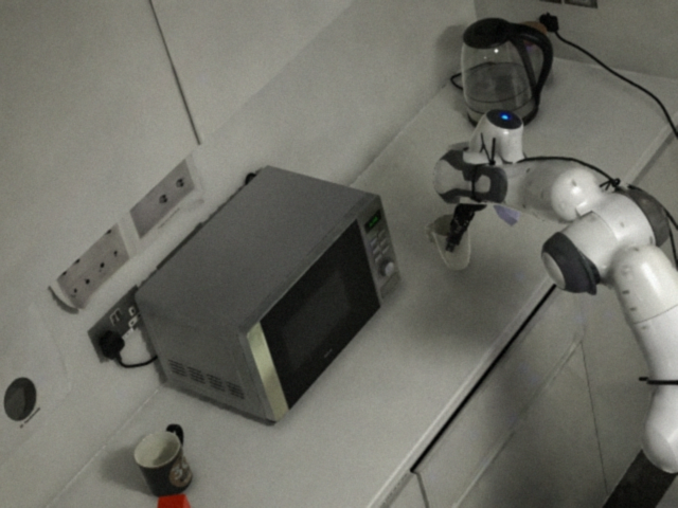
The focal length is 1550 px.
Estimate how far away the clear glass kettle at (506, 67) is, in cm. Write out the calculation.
Real size ≈ 20.1 cm
Edges: (461, 71), (551, 65)
Size in pixels = √((551 − 461)² + (71 − 65)²) = 90 px
Distance from the camera = focal length × real size ÷ size in pixels = 1550 × 20.1 ÷ 90 = 346.2 cm
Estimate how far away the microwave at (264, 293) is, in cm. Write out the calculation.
Real size ≈ 52.6 cm
Edges: (180, 386), (360, 190)
Size in pixels = √((360 − 180)² + (386 − 190)²) = 266 px
Distance from the camera = focal length × real size ÷ size in pixels = 1550 × 52.6 ÷ 266 = 306.5 cm
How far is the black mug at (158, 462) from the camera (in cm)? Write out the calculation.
Real size ≈ 9.2 cm
Edges: (138, 467), (186, 456)
Size in pixels = √((186 − 138)² + (467 − 456)²) = 49 px
Distance from the camera = focal length × real size ÷ size in pixels = 1550 × 9.2 ÷ 49 = 291.0 cm
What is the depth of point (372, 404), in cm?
297.4
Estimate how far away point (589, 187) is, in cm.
254.5
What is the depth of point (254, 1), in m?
2.649
